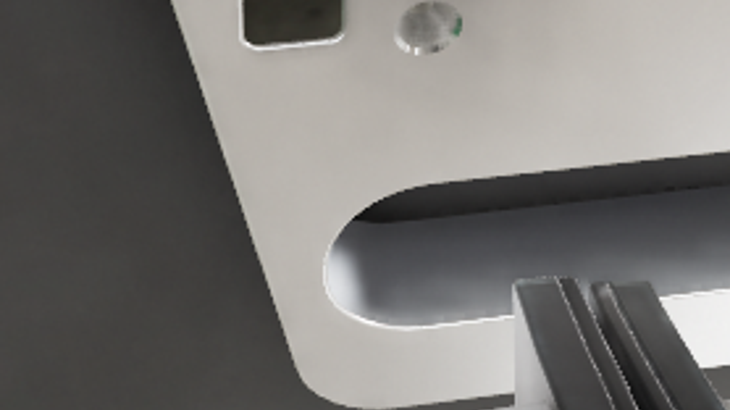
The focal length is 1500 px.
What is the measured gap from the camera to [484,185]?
223mm

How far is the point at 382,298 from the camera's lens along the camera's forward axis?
8.38 inches

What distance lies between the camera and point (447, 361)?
0.713 ft

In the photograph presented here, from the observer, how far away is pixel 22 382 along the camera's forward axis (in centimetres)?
23.8

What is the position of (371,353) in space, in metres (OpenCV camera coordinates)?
(0.001, 0.021, 0.213)

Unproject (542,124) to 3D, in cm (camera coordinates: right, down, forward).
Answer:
(2.2, -1.0, 18.5)

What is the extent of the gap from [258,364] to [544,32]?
93mm

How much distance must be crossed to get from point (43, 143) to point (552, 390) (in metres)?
0.09

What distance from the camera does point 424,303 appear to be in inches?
8.40

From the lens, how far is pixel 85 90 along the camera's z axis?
0.20 meters

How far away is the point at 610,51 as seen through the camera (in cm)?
17.8

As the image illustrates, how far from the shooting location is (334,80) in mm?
173

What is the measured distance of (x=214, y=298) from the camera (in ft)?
0.76

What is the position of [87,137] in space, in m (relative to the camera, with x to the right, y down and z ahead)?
(-0.038, -0.009, 0.202)
